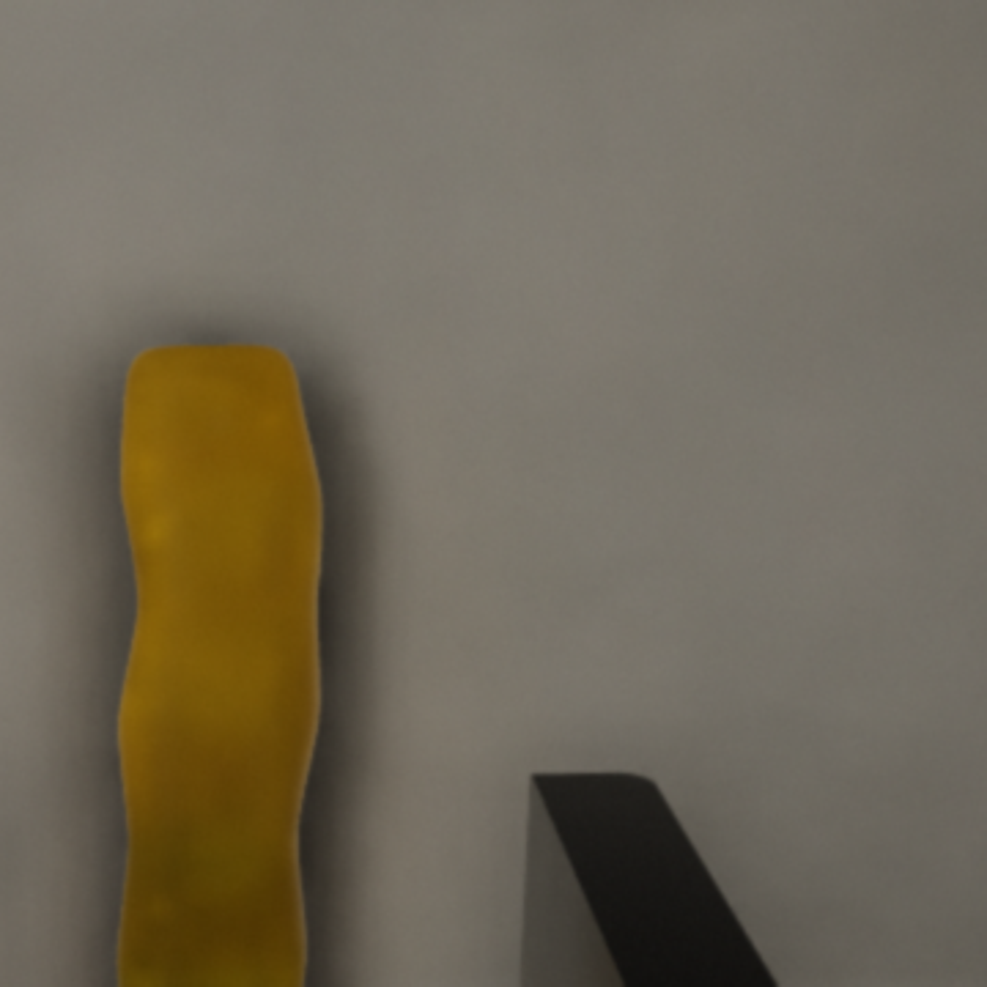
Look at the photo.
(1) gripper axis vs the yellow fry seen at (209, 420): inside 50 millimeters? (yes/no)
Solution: yes
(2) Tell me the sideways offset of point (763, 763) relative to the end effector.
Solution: Should be 39 millimeters to the right.
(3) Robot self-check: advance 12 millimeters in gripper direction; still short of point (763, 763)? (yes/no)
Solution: yes
